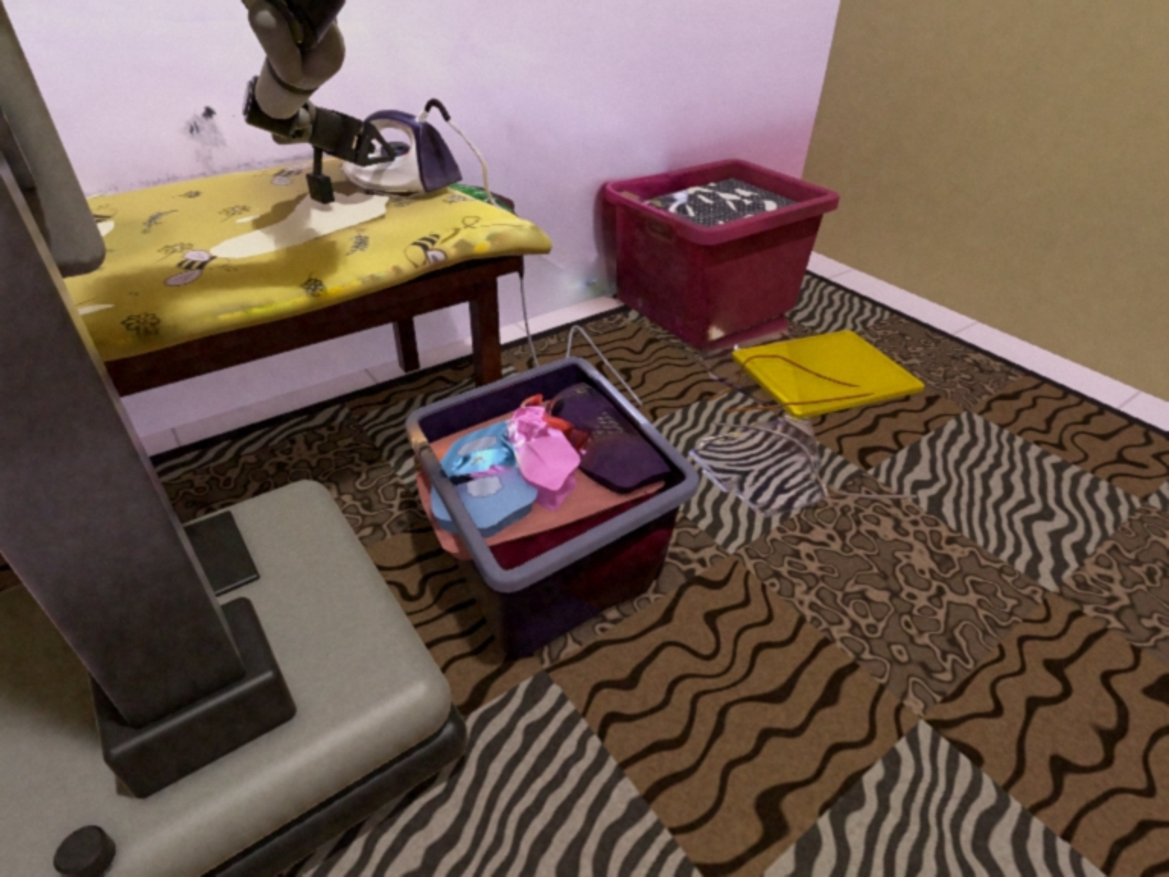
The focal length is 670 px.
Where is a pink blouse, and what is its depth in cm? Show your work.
Position in the image: (538, 446)
Edges: (519, 467), (569, 444)
Size in pixels = sqrt((569 - 519)^2 + (467 - 444)^2) = 55 px
Real size ≈ 8.7 cm
Distance from the camera = focal length * real size / size in pixels = 670 * 8.7 / 55 = 106.0 cm
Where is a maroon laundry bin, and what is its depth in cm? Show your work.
Position in the image: (725, 267)
Edges: (616, 271), (818, 230)
Size in pixels = sqrt((818 - 616)^2 + (271 - 230)^2) = 206 px
Real size ≈ 55.6 cm
Distance from the camera = focal length * real size / size in pixels = 670 * 55.6 / 206 = 180.8 cm
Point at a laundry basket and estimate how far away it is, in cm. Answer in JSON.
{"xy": [524, 612], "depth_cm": 92.9}
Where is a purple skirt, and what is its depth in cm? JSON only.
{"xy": [606, 440], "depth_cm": 107.7}
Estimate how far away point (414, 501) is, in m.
1.270
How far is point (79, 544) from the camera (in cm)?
49.9
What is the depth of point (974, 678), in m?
1.013
